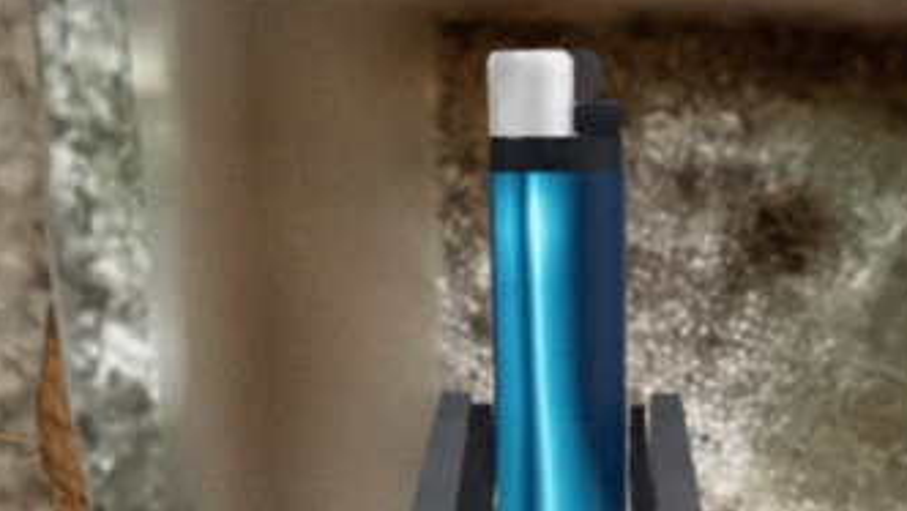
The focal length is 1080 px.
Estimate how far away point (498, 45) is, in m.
0.20
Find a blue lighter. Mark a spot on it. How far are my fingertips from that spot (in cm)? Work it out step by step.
Where the fingertips would meet: pixel (561, 433), depth ≈ 14.9 cm
Blue lighter: pixel (561, 137), depth ≈ 13.5 cm
Forward = object depth − fingertip depth = 13.5 − 14.9 = -1.4 cm
Right of the fingertips ≈ 0.0 cm
Down from the fingertips ≈ -3.9 cm
Total distance = √(forward² + right² + down²) = √((-1.4)² + 0.0² + (-3.9)²) = 4.1 cm
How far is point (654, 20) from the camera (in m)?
0.20
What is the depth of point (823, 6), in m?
0.19
